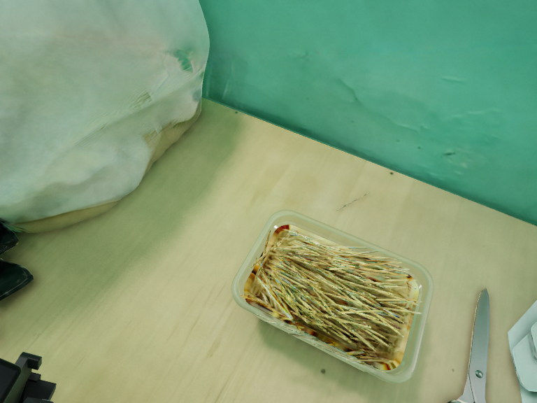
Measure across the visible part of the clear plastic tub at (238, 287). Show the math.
True size ≈ 17.8 cm
Opposite edges: (249, 252), (424, 332)
Size in the image = √((424 - 249)² + (332 - 252)²) = 192 px
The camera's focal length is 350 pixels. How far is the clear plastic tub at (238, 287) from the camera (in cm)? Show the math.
Depth = focal length × true size / size in the image = 350 × 17.8 / 192 = 32.4 cm
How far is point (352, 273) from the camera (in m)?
0.335
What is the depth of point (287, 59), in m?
0.466
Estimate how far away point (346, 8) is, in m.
0.381
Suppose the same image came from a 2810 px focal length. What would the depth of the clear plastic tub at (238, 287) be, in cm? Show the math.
Depth = focal length × true size / size in the image = 2810 × 17.8 / 192 = 260.5 cm
